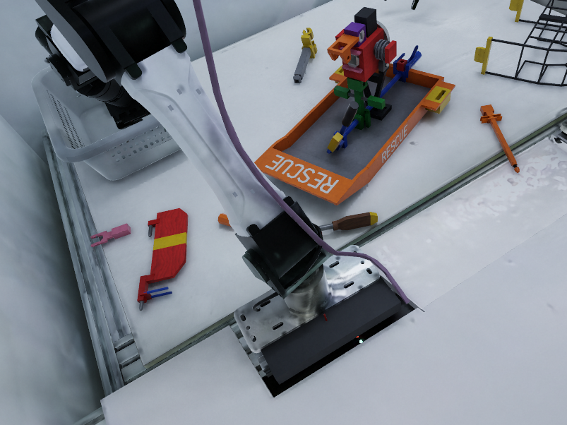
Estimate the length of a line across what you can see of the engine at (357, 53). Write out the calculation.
Actual size ~ 9.8 cm
Edge pixels: (342, 68), (385, 27)
Size in the image = sqrt((385 - 342)**2 + (68 - 27)**2) = 59 px
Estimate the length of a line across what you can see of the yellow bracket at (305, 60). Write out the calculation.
Actual size ~ 11.7 cm
Edge pixels: (302, 79), (312, 29)
Size in the image = sqrt((312 - 302)**2 + (79 - 29)**2) = 51 px
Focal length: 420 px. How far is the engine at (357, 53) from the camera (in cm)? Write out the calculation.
Distance = focal length * actual size / size in the image = 420 * 9.8 / 59 = 69.8 cm
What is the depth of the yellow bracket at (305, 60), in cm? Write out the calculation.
Distance = focal length * actual size / size in the image = 420 * 11.7 / 51 = 96.4 cm
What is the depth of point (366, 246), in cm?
65.2
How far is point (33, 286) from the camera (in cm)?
67.7
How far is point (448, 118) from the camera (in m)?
0.809
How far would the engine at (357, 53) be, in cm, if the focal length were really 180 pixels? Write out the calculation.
Distance = focal length * actual size / size in the image = 180 * 9.8 / 59 = 29.9 cm
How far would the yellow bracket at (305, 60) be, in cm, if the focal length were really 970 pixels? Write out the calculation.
Distance = focal length * actual size / size in the image = 970 * 11.7 / 51 = 222.5 cm
